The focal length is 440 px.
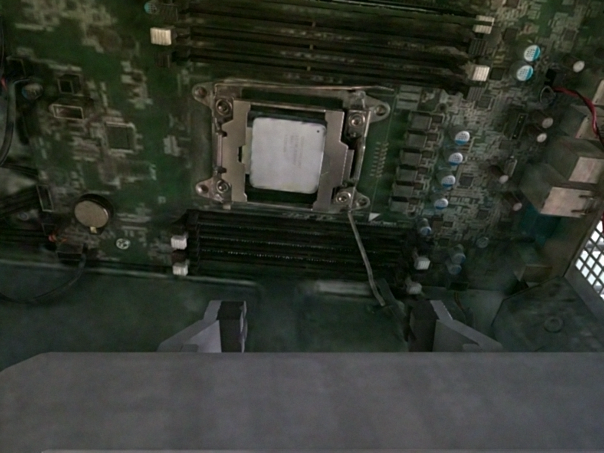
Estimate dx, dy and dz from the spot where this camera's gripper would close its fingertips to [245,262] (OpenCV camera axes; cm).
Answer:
(-4.6, -1.4, 9.5)

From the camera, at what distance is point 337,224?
270 mm

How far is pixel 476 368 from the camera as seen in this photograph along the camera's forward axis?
127mm

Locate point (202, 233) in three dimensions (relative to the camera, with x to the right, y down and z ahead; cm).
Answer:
(-6.2, 0.5, 27.1)

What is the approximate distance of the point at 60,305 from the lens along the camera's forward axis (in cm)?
25.4

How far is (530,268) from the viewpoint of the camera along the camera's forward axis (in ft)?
0.848

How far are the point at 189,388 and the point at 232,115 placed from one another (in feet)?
0.502

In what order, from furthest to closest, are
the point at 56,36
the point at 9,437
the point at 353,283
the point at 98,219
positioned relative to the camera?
the point at 353,283, the point at 98,219, the point at 56,36, the point at 9,437

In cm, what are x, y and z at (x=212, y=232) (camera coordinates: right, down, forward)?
(-5.6, 0.4, 27.3)

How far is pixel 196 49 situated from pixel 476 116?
0.149 meters

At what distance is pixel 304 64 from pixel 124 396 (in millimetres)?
166

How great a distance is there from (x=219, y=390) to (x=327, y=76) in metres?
0.164

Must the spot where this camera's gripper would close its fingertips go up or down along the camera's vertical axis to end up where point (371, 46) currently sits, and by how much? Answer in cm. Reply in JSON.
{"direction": "up", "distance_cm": 12.4}

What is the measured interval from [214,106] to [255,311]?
122 millimetres

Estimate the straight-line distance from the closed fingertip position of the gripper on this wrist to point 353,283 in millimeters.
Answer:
110

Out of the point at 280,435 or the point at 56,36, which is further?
the point at 56,36

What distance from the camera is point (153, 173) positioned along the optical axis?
0.254 metres

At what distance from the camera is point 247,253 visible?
0.915 feet

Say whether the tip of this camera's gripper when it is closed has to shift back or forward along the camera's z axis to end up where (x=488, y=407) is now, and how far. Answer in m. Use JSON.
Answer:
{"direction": "back", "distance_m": 0.075}

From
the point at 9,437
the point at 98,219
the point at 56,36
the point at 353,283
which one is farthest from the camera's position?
the point at 353,283

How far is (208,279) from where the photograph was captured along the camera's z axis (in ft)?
0.934

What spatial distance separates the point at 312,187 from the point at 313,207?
0.012 metres

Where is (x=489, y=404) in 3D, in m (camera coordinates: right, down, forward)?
(0.049, 0.046, 0.115)

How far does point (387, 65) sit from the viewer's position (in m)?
0.221

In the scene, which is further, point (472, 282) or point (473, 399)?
point (472, 282)

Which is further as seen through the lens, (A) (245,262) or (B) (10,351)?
(A) (245,262)

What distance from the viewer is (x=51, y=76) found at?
0.224m
